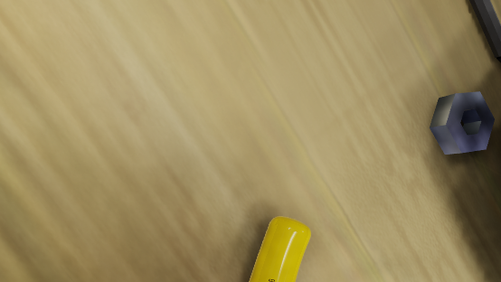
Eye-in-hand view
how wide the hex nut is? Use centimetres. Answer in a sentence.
A grasp on the hex nut requires a jaw opening of about 2.9cm.
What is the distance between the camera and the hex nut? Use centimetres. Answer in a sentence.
The camera is separated from the hex nut by 15.2cm.
